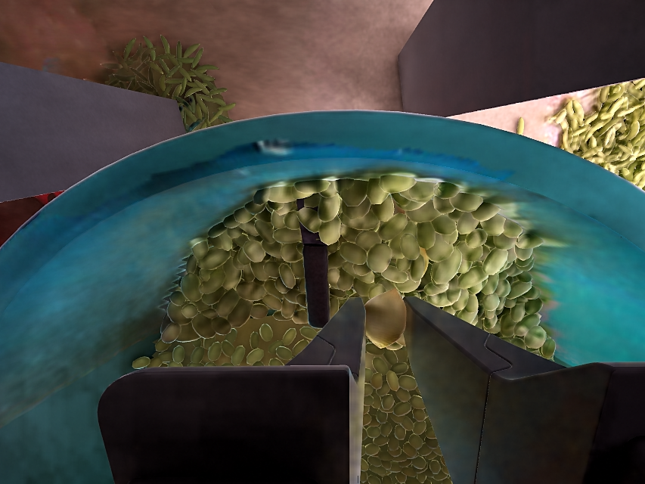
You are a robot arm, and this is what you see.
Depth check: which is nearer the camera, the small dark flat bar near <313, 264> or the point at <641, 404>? point at <641, 404>
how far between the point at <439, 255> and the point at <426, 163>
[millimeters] 67
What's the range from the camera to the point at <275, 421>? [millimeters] 39
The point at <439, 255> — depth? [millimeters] 171
